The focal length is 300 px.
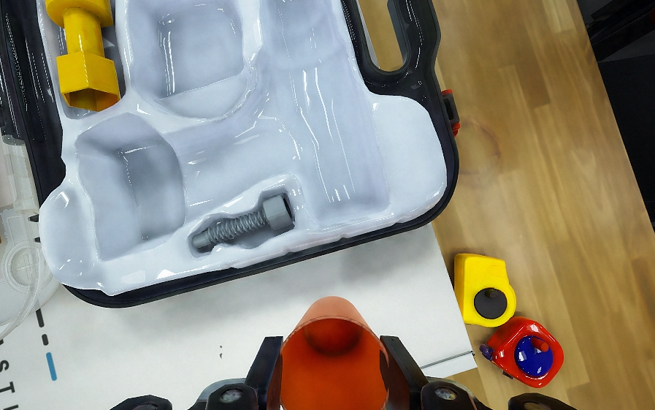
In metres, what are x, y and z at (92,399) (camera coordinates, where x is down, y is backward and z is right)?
(0.127, -0.195, -0.154)

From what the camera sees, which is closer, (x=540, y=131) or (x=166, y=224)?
(x=166, y=224)

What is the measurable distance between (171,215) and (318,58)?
0.135 metres

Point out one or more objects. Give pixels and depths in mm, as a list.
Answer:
- yellow tape measure (491, 304): 295 mm
- red tape measure (523, 356): 297 mm
- grey toy bolt (275, 218): 151 mm
- orange cup (321, 347): 157 mm

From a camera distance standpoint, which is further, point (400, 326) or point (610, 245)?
point (610, 245)

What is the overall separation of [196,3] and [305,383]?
220 mm

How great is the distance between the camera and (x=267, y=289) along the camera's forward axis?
20.5 centimetres

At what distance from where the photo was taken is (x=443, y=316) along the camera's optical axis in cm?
21.1

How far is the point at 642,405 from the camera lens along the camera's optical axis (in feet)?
1.087

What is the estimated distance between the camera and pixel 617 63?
0.833 m

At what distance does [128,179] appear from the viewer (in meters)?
0.183

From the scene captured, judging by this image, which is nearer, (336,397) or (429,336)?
(336,397)

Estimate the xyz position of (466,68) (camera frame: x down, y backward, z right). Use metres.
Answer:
(-0.151, -0.339, 0.154)

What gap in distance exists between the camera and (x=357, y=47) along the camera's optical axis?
0.598 ft

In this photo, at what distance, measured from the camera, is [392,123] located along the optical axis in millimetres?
156

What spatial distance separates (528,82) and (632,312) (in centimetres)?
26.7

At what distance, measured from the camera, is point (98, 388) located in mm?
196

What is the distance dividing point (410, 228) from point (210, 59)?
159 millimetres
